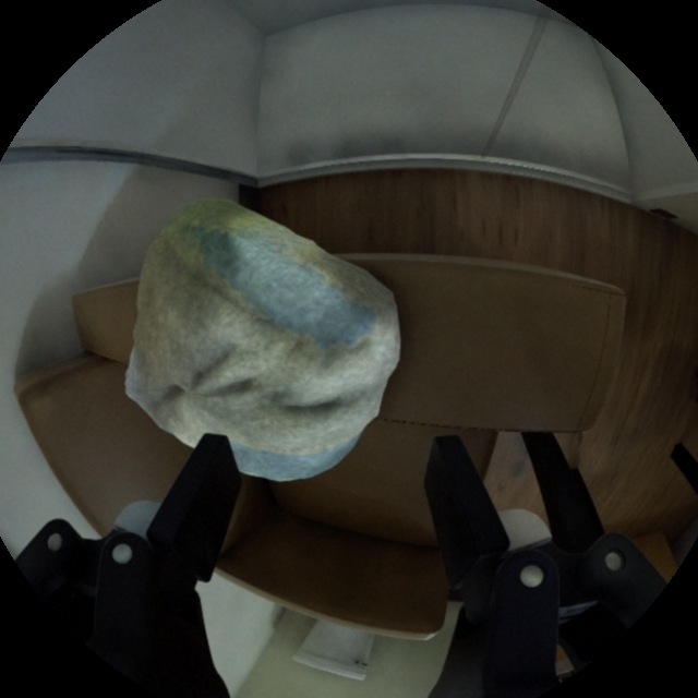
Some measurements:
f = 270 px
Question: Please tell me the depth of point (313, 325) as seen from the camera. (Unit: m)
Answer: 0.103 m

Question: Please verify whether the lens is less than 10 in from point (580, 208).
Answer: no

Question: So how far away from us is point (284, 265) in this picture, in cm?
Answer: 10.0 cm

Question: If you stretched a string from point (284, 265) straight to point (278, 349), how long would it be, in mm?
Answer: 33 mm

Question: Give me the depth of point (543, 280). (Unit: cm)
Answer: 11.5 cm

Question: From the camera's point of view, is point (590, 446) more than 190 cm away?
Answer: no

